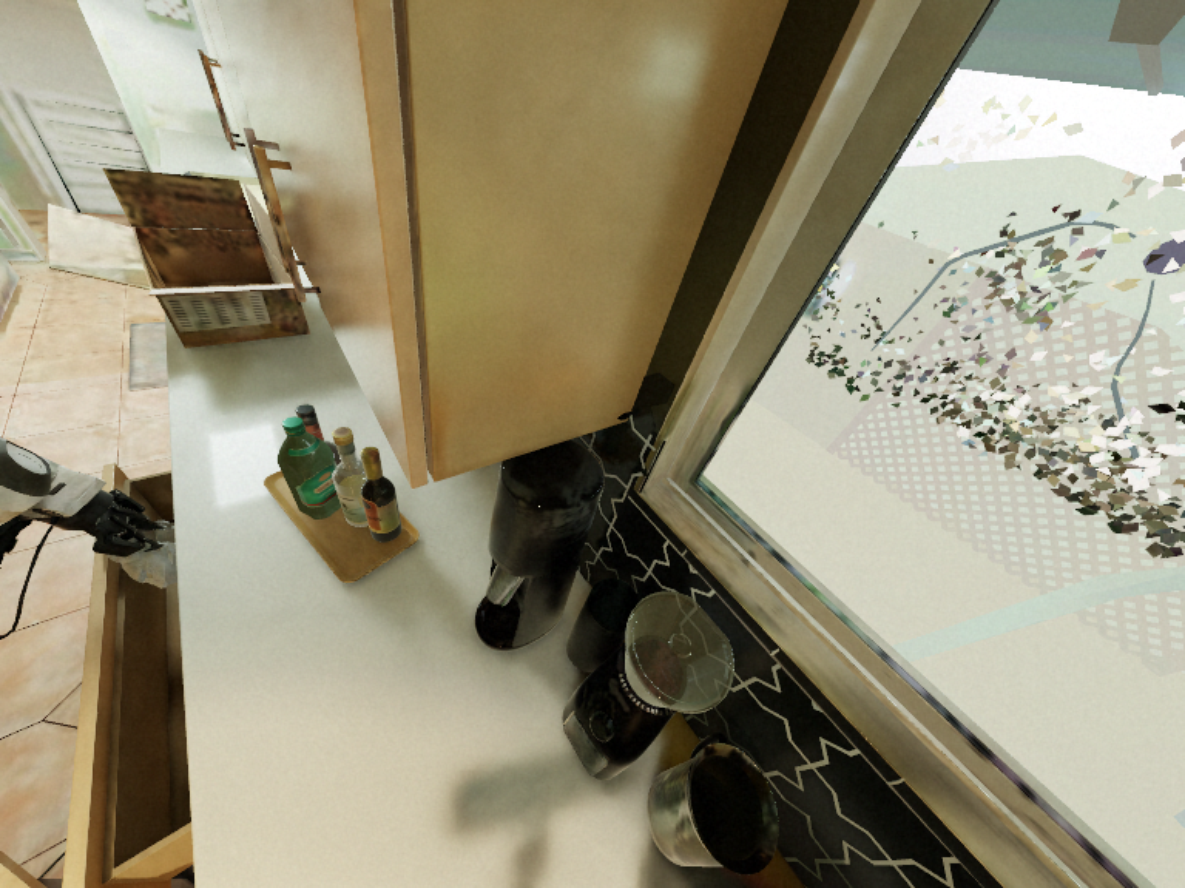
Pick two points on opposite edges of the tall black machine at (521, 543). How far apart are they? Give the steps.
Real span ≈ 14.1 cm
Edges: (487, 537), (581, 554)
Span in pixels = √((581 − 487)² + (554 − 537)²) = 96 px
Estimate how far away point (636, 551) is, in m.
0.669
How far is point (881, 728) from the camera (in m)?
0.433
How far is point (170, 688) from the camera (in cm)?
74.2
